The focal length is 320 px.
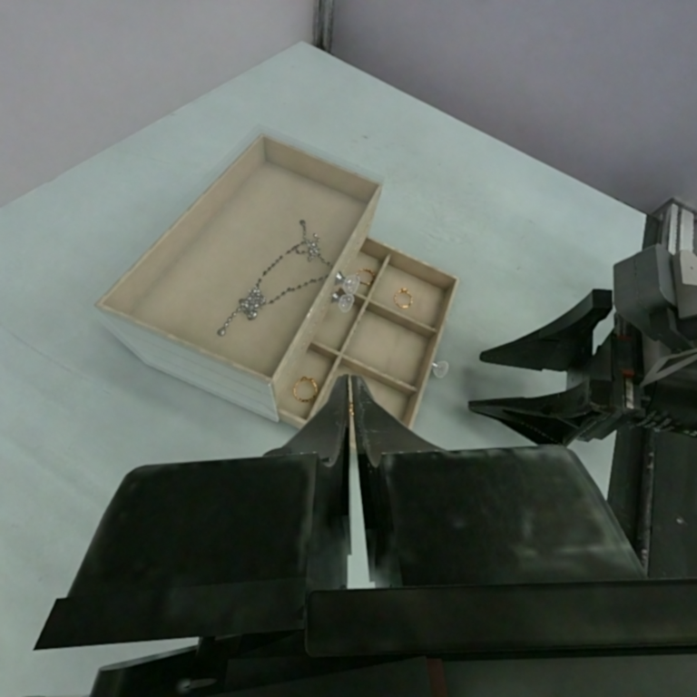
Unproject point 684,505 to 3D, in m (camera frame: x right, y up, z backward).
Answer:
(0.343, -0.160, -0.322)

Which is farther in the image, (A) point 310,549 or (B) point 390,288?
(B) point 390,288

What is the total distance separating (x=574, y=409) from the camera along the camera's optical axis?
208 millimetres

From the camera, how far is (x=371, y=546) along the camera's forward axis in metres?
0.072

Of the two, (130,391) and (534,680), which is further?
(130,391)

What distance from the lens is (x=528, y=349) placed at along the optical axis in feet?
0.954

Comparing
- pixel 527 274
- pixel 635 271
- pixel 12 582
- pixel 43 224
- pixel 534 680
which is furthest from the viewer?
pixel 527 274

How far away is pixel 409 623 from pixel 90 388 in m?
0.347

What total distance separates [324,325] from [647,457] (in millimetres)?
384

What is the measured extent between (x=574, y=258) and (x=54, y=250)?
65.0 centimetres

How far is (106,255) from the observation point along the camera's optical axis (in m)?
0.338

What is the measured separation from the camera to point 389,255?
371 mm

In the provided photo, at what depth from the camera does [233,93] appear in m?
0.496

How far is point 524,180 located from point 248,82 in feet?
1.578

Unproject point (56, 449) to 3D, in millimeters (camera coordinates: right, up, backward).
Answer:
(-237, -82, -256)

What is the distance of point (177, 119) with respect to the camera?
17.68 inches

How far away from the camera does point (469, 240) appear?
1.444 ft

